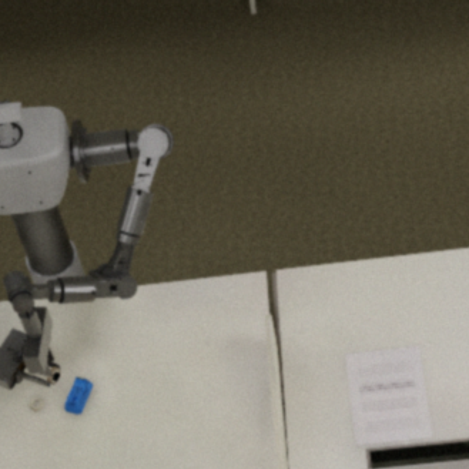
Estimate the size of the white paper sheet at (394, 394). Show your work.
Actual size ≈ 21.0 cm
Edges: (351, 400), (426, 391)
Apparent size = √((426 − 351)² + (400 − 391)²) = 76 px
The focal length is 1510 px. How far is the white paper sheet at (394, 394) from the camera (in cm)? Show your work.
Distance = focal length × actual size ÷ apparent size = 1510 × 21.0 ÷ 76 = 417.2 cm
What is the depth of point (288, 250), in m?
5.557
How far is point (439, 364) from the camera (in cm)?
424.2
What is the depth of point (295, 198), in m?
5.677
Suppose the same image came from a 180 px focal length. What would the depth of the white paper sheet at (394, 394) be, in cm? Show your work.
Distance = focal length × actual size ÷ apparent size = 180 × 21.0 ÷ 76 = 49.7 cm
